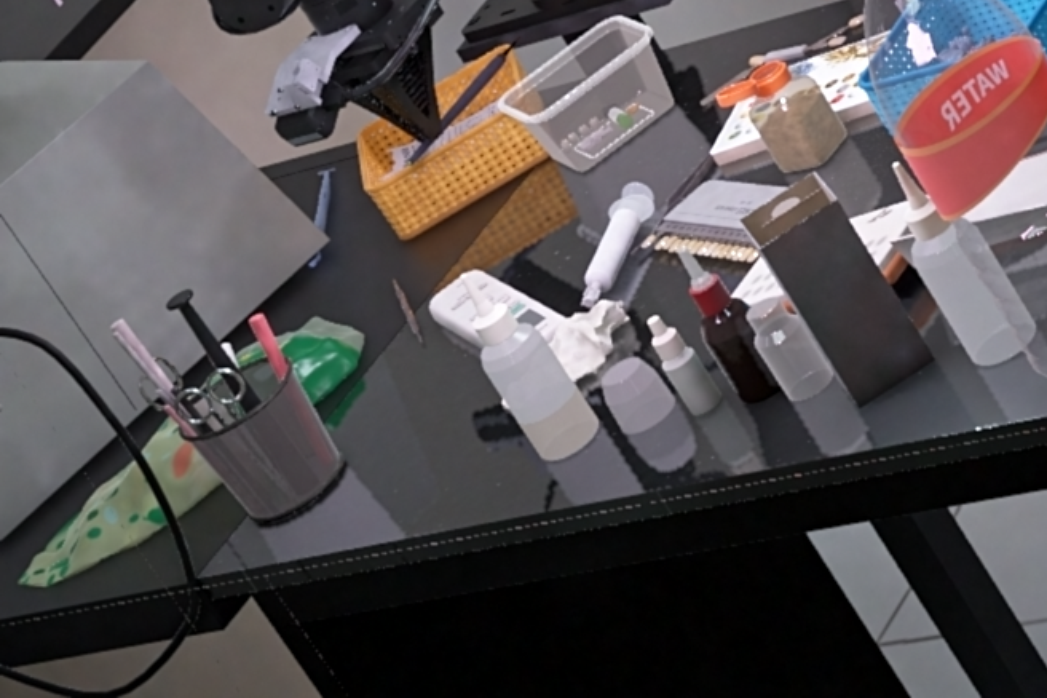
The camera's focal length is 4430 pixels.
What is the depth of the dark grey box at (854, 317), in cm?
252.3
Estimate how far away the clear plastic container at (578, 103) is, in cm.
314.7
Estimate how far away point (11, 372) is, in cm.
305.1
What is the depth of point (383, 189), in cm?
311.3
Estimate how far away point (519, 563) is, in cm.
267.3
